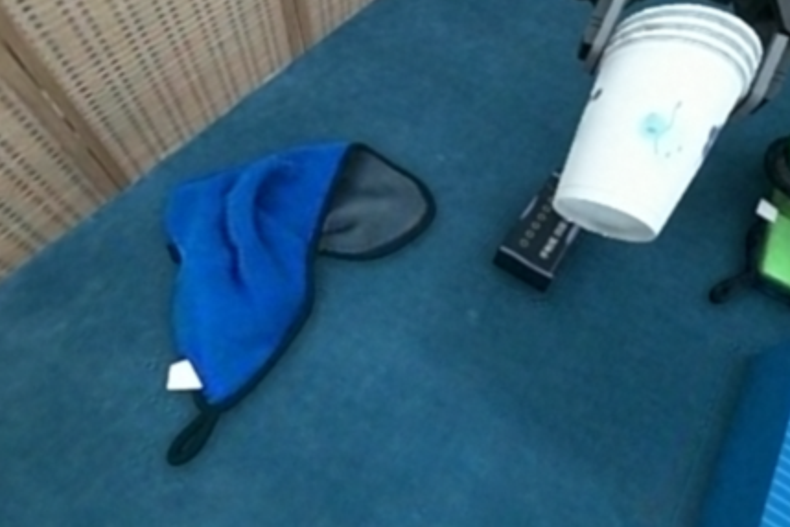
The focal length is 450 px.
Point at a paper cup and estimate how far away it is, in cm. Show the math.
Location: (645, 74)
Edges: (587, 103), (701, 160)
Apparent span = √((701 − 587)² + (160 − 103)²) = 127 px
True span ≈ 6.0 cm
Distance = focal length × true span ÷ apparent span = 450 × 6.0 ÷ 127 = 21.3 cm
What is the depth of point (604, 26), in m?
0.233
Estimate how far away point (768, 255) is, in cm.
38.6
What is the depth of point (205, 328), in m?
0.342
